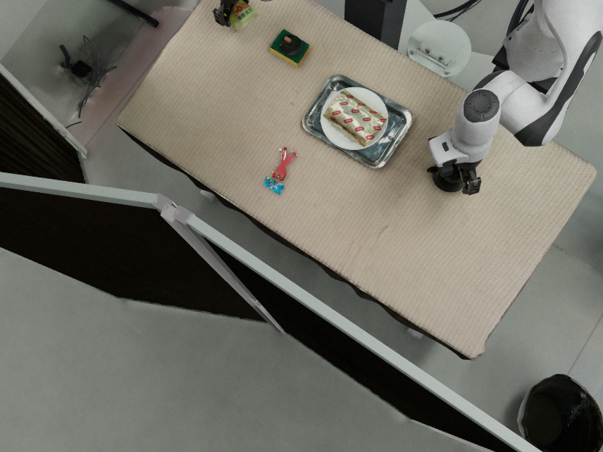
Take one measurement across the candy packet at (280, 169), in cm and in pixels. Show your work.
Actual size ≈ 12.9 cm
Opposite edges: (271, 190), (290, 148)
Apparent size = √((290 − 271)² + (190 − 148)²) = 46 px
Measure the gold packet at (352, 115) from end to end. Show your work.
Actual size ≈ 15.5 cm
Opposite edges: (331, 102), (378, 133)
Apparent size = √((378 − 331)² + (133 − 102)²) = 56 px
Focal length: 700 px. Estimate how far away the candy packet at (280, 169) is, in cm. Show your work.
Distance = focal length × actual size ÷ apparent size = 700 × 12.9 ÷ 46 = 196.3 cm
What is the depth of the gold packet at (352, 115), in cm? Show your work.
Distance = focal length × actual size ÷ apparent size = 700 × 15.5 ÷ 56 = 193.8 cm
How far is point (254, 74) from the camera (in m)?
2.00
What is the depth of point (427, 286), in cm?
183.6
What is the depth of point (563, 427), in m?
2.41
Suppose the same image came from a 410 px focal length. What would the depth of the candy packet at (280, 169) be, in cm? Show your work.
Distance = focal length × actual size ÷ apparent size = 410 × 12.9 ÷ 46 = 115.0 cm
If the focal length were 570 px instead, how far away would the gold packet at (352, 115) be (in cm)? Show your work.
Distance = focal length × actual size ÷ apparent size = 570 × 15.5 ÷ 56 = 157.8 cm
